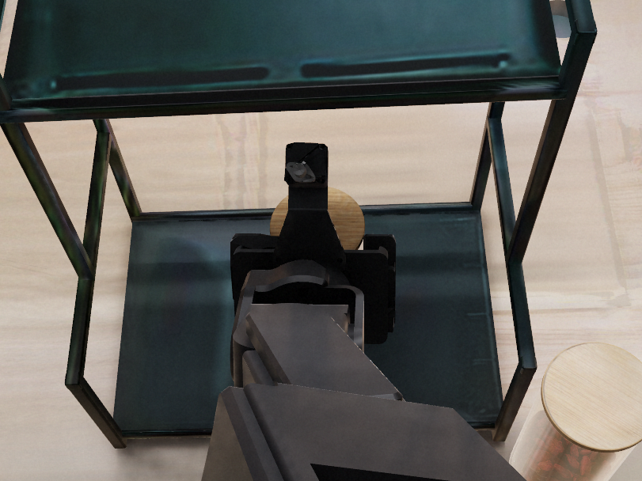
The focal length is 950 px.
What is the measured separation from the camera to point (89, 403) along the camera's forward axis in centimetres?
63.1

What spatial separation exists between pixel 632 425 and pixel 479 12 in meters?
0.25

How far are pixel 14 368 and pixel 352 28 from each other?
42.0cm

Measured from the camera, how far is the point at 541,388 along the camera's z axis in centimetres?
56.8

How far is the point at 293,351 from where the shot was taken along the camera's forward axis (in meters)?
0.42

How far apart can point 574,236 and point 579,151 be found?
0.09m

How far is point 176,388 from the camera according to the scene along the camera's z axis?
0.73m

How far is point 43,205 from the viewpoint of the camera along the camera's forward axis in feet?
1.83

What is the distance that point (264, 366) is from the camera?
43.4 centimetres

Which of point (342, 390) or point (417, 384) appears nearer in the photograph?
point (342, 390)

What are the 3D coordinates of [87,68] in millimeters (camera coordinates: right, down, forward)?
(-123, -91, 500)

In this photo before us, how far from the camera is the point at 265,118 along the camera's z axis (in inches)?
34.41

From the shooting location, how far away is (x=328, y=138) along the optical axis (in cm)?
86.0

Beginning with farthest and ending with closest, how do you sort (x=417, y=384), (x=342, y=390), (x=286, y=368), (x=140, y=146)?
(x=140, y=146)
(x=417, y=384)
(x=286, y=368)
(x=342, y=390)

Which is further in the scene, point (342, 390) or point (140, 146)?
point (140, 146)

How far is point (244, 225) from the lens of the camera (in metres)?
0.80

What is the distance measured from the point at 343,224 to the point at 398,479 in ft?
1.32

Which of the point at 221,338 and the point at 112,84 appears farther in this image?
the point at 221,338

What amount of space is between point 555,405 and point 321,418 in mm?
278

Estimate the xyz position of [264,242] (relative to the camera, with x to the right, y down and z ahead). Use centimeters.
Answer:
(-3.8, 0.1, 63.9)

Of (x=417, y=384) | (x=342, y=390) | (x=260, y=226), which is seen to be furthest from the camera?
(x=260, y=226)

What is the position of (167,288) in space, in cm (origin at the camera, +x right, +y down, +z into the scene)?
(-12.5, 3.9, 77.4)

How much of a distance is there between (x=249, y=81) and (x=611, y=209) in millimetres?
432
